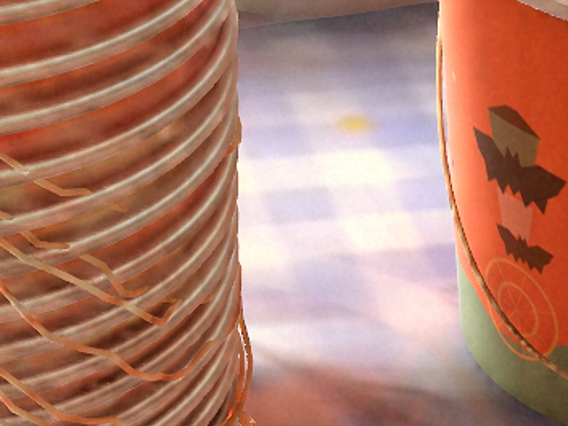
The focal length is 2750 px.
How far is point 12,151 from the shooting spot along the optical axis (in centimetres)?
56.9

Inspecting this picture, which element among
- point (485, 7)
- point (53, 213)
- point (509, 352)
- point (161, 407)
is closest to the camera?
point (53, 213)

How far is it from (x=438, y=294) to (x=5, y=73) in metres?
0.285

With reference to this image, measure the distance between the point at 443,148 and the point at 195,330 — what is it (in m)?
0.155

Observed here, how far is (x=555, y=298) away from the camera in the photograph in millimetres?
735

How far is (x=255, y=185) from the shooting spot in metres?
0.872

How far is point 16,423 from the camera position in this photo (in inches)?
23.57

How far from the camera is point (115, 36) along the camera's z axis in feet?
1.878

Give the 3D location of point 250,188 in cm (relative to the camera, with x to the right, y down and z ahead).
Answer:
(-1.1, -0.8, 87.0)

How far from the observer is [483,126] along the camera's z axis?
72.8 centimetres

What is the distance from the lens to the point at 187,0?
1.930ft

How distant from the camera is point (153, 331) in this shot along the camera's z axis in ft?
2.016

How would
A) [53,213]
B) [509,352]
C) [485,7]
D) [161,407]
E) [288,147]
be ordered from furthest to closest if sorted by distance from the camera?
1. [288,147]
2. [509,352]
3. [485,7]
4. [161,407]
5. [53,213]

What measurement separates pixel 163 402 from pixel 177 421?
0.010m

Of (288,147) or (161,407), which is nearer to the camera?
(161,407)

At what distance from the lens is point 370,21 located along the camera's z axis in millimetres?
970

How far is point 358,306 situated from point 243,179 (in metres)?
0.082

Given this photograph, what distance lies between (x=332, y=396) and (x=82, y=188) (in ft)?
0.678

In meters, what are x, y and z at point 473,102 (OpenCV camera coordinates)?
(0.050, -0.029, 0.729)

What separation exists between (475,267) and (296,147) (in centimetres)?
15.0

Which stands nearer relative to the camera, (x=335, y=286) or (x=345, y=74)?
(x=335, y=286)

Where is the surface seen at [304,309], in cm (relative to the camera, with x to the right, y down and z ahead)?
(0.6, 2.8, 81.0)

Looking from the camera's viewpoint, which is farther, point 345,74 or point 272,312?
point 345,74
